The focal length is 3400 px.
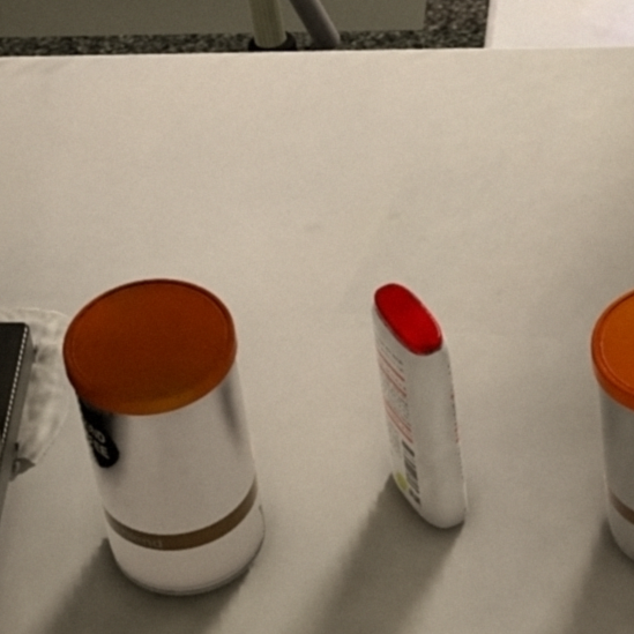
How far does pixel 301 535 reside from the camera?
157.1 cm

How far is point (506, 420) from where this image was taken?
63.29 inches

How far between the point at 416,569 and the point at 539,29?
2.009 feet

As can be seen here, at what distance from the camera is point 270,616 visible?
1.539 metres

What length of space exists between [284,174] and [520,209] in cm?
12.6

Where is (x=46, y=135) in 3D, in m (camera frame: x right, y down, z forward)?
(-0.142, -0.095, 1.787)

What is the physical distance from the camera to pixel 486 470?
1587 mm

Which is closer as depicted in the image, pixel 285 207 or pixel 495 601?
pixel 495 601

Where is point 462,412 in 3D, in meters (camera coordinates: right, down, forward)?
(0.069, 0.046, 1.614)

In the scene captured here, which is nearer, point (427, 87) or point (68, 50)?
point (427, 87)

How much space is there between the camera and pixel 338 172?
5.717ft

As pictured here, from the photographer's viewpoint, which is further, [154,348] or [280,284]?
[280,284]

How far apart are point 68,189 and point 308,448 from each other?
9.09 inches

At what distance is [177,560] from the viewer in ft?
5.035

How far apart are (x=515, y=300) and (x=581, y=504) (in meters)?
0.138

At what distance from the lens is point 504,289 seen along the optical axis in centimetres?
167.0

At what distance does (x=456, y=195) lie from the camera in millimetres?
1721
